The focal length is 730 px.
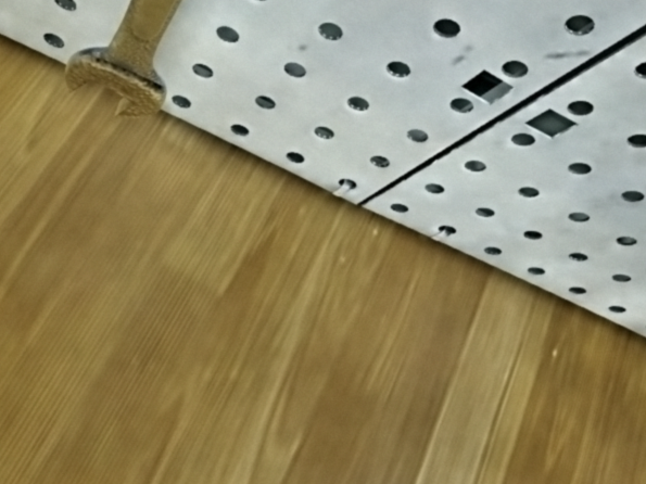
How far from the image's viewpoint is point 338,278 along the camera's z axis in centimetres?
31.0

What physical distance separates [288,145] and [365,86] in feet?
0.181

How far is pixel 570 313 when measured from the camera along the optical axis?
0.366 m

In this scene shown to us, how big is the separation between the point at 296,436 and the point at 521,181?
0.129 meters

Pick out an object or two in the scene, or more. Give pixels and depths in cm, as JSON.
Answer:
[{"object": "wrench", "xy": [141, 32], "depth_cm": 18.5}]

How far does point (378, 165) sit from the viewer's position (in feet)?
0.943

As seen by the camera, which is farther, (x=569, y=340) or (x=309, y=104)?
(x=569, y=340)

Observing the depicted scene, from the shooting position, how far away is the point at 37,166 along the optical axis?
0.865 ft

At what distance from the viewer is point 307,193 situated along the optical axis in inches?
12.35

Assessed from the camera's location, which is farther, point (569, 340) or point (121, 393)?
point (569, 340)

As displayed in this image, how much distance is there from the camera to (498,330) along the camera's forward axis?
343 mm

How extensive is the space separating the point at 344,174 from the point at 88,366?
0.124 meters

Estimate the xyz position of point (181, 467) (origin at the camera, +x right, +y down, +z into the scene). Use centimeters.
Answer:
(-5.1, 8.1, 26.2)

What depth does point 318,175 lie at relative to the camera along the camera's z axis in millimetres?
305

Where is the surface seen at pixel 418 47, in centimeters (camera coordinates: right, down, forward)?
(2.9, -5.9, 22.1)

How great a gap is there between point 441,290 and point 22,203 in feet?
0.595

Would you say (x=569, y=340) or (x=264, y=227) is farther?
(x=569, y=340)

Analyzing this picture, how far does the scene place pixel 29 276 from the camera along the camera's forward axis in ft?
0.832
